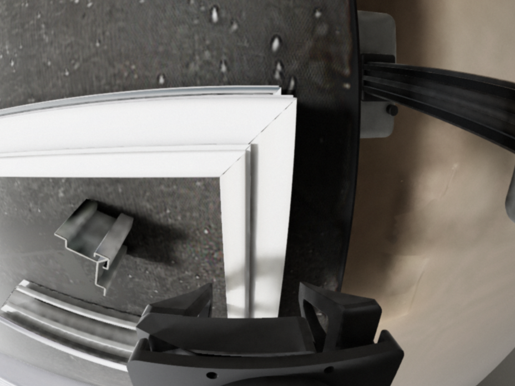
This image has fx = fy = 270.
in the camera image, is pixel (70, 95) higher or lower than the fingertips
In the camera image, pixel (70, 95) appears higher than the fingertips.
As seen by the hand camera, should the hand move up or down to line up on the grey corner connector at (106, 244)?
In the picture, up.
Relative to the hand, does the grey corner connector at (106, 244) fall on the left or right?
I'm going with left.
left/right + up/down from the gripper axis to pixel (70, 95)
It's 14.8 centimetres left and 14.2 centimetres up.
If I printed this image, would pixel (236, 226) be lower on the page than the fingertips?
No.
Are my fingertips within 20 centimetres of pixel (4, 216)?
no
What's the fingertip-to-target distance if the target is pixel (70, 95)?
Something like 20.7 centimetres.
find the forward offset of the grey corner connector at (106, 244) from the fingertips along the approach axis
1.1 centimetres in the pointing direction.
